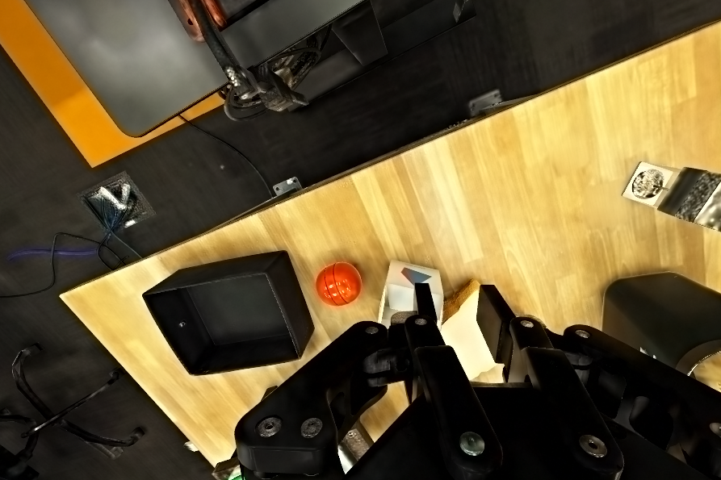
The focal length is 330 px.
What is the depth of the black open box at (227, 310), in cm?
44.6
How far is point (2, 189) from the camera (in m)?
1.160
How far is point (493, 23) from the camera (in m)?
0.935
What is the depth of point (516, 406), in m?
0.088
